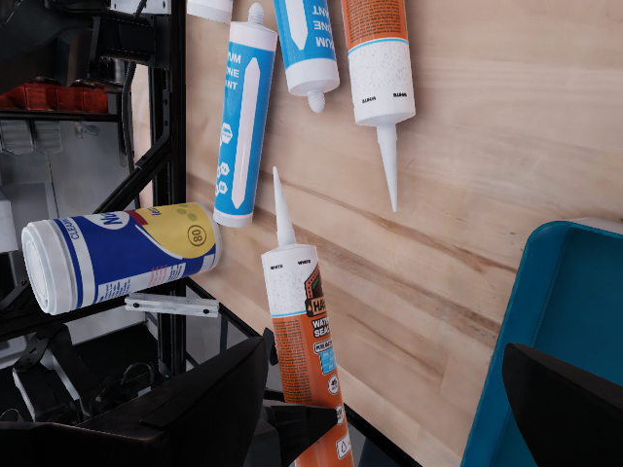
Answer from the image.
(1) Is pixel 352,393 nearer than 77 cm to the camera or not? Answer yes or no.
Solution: yes
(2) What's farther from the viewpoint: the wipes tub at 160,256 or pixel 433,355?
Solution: The wipes tub at 160,256.
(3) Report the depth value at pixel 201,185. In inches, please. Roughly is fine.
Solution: The depth is 23 in.
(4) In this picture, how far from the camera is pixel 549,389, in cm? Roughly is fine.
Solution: Somewhere near 8 cm.
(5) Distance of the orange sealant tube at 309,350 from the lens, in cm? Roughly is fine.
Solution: 30 cm, roughly.
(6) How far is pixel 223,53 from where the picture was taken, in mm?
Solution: It's roughly 476 mm from the lens.
